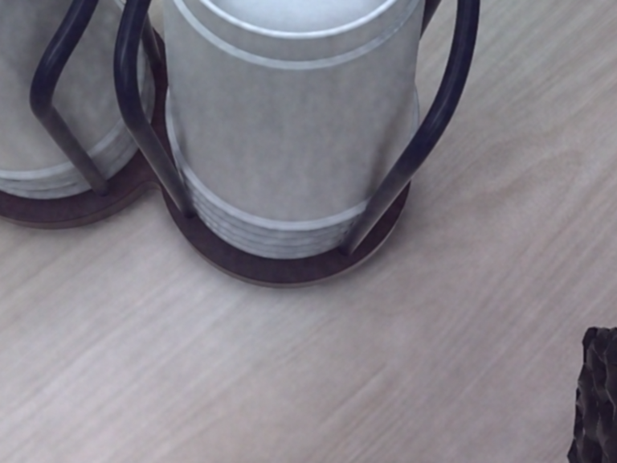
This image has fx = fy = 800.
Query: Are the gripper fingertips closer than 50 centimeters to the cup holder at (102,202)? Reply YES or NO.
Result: YES.
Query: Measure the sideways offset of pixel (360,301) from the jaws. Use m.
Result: Right by 0.032 meters.
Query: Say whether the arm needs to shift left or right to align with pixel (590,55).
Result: Right.
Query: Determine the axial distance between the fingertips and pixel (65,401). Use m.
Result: 0.154 meters.
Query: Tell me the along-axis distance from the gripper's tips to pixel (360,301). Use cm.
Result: 18.3 centimeters.
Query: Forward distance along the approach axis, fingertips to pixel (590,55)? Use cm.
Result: 26.8 centimeters.
